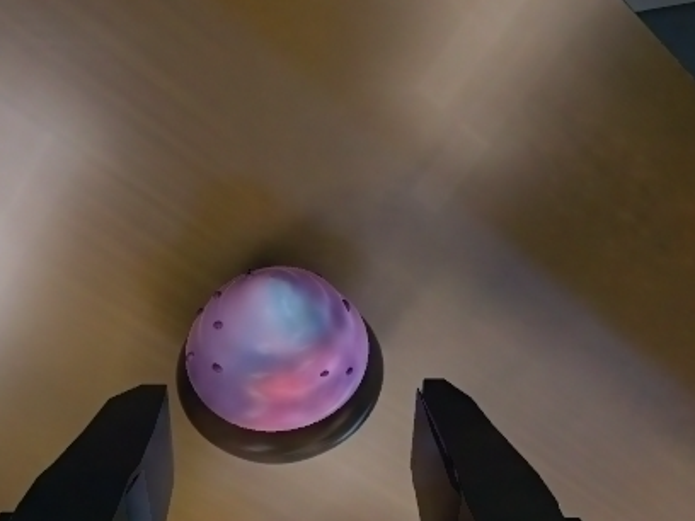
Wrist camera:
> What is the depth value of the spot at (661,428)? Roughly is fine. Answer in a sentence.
Measured from the camera, the spot at (661,428) is 8 inches away.
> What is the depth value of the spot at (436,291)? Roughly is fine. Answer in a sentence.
Measured from the camera, the spot at (436,291) is 7 inches away.
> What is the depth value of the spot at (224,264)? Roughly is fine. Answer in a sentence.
Measured from the camera, the spot at (224,264) is 6 inches away.
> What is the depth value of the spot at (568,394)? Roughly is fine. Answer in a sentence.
Measured from the camera, the spot at (568,394) is 7 inches away.
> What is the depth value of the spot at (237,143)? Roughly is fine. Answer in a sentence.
Measured from the camera, the spot at (237,143) is 6 inches away.
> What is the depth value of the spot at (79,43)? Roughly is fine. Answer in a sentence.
Measured from the camera, the spot at (79,43) is 5 inches away.
